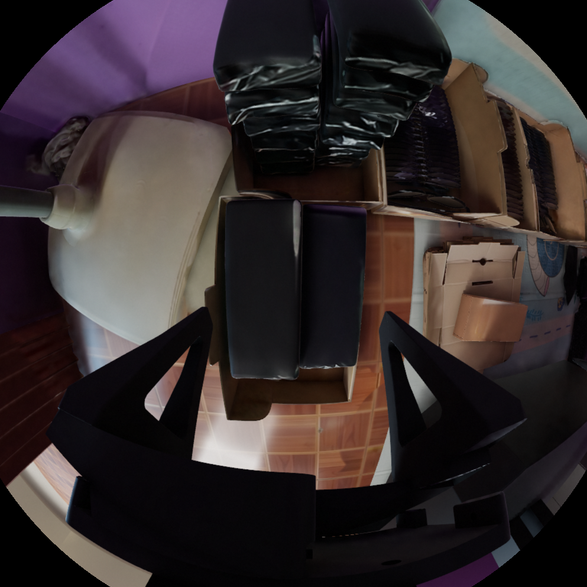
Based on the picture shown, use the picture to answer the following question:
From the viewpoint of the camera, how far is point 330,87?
165mm

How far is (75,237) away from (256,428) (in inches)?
17.87

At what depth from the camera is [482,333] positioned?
11.04 inches

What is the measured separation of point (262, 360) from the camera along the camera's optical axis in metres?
0.235

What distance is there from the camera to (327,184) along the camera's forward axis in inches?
12.16

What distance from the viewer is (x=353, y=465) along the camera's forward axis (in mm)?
401

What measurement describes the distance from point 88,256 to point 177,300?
0.172m

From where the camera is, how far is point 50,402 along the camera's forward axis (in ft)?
0.842

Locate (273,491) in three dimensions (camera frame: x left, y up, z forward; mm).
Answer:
(3, -35, 31)

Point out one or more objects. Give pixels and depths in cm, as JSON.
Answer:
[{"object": "small cardboard box", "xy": [489, 318], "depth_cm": 27.6}]

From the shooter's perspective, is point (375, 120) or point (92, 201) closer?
point (375, 120)

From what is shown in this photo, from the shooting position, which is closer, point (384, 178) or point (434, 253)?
point (384, 178)

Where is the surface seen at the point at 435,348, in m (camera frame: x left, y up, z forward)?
(-0.050, -0.019, 0.072)

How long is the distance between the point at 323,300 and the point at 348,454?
0.354 m

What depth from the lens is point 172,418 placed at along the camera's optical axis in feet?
0.279

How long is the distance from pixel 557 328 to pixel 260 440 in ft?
2.595

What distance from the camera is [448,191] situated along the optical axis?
0.988ft

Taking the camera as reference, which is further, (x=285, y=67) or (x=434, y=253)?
(x=434, y=253)
